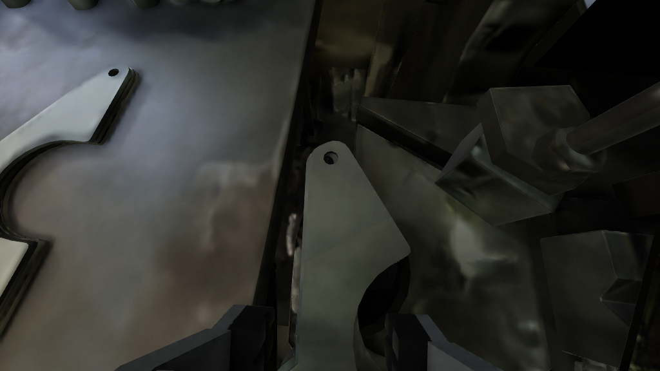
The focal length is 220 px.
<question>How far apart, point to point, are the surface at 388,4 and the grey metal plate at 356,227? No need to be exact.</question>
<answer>about 25 centimetres</answer>
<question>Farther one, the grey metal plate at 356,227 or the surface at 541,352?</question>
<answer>the surface at 541,352</answer>
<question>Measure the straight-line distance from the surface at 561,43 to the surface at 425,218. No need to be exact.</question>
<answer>about 49 centimetres</answer>
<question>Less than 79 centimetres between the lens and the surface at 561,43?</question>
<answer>yes</answer>
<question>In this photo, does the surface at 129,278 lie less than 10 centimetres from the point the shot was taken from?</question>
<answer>no</answer>
